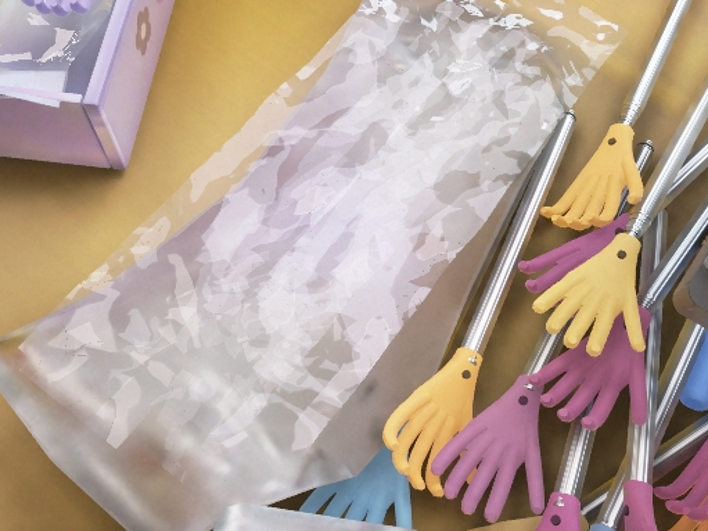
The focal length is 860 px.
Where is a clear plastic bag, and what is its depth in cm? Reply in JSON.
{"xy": [180, 369], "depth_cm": 32.9}
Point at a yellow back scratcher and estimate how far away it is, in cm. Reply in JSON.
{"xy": [615, 165], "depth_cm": 39.1}
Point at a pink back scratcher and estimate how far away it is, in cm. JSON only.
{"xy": [511, 419], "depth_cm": 34.4}
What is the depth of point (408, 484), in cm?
34.1
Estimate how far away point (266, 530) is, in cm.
30.4
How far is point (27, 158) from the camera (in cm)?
42.1
